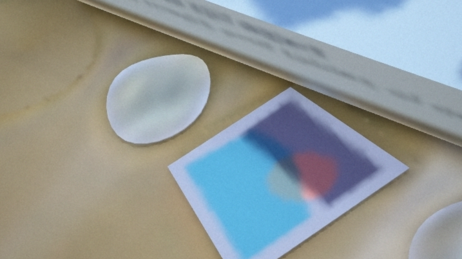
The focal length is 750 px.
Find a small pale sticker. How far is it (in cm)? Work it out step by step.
Position in the image: (167, 94)
Edges: (107, 109), (210, 89)
Apparent span = sqrt((210 - 107)^2 + (109 - 89)^2) = 105 px
Physical span ≈ 4.1 cm
Distance from the camera = focal length * physical span / apparent span = 750 * 4.1 / 105 = 29.3 cm
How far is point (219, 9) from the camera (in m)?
0.257
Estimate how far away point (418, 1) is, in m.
0.239
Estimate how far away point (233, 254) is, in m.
0.253
